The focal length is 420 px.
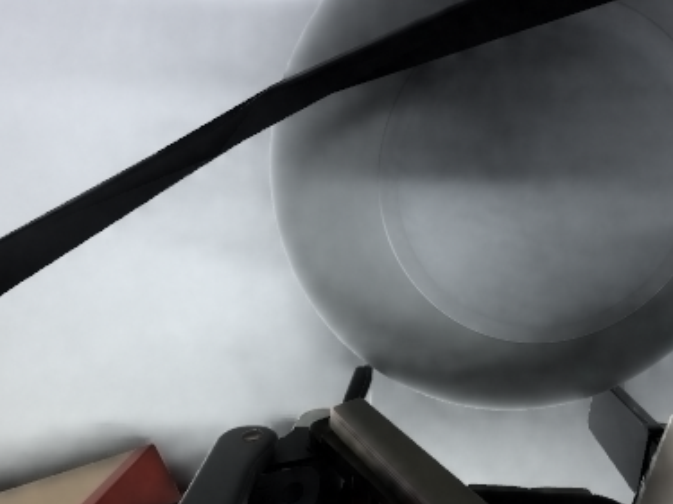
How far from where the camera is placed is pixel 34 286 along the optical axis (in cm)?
20.3

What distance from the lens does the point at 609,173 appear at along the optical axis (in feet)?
0.296

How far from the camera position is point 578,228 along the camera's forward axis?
0.306 feet

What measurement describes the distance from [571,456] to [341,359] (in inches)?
4.58

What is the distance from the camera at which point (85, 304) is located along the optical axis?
200mm

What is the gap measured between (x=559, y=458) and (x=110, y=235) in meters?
0.214

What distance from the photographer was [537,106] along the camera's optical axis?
0.092 metres

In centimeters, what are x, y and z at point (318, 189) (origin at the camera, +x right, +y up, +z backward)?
(-0.1, 1.4, -11.0)

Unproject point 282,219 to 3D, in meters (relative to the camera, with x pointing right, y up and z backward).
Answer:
(-0.011, 0.008, -0.127)

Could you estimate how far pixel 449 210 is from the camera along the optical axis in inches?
3.93

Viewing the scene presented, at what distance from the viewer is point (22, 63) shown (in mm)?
190

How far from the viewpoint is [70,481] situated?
0.197m

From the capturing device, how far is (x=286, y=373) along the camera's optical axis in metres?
0.187

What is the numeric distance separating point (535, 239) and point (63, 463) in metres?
0.228

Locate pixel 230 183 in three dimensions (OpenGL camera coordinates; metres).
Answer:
(-0.035, 0.024, -0.180)
